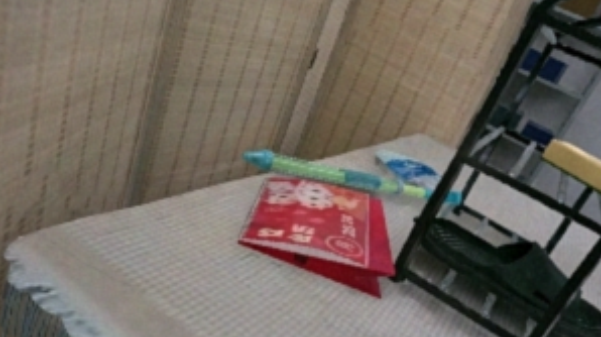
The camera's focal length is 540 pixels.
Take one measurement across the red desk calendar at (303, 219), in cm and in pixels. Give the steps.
Physical span ≈ 18.7 cm
Endpoints: (254, 200), (390, 253)
Apparent span = √((390 - 254)² + (253 - 200)²) = 146 px
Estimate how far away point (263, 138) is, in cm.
121.0
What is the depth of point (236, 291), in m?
0.54
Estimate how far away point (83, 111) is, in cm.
61.6
